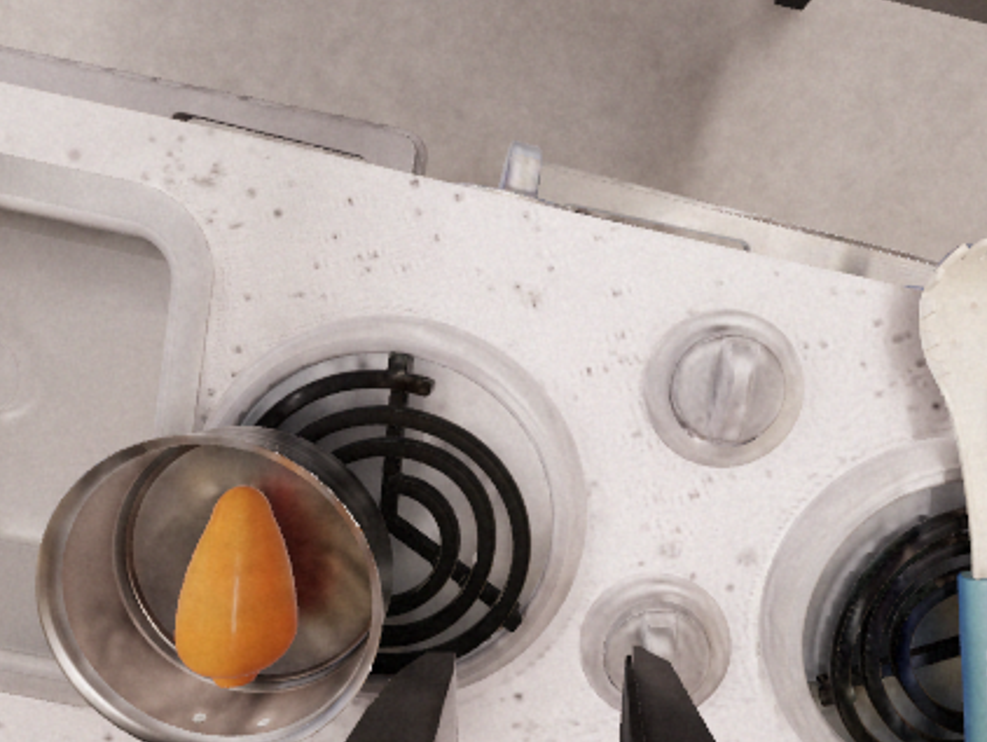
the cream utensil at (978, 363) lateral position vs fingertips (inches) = 5 to the right
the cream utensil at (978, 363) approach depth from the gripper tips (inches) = 3
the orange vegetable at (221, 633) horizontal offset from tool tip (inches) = 4 to the left
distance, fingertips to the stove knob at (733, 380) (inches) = 4
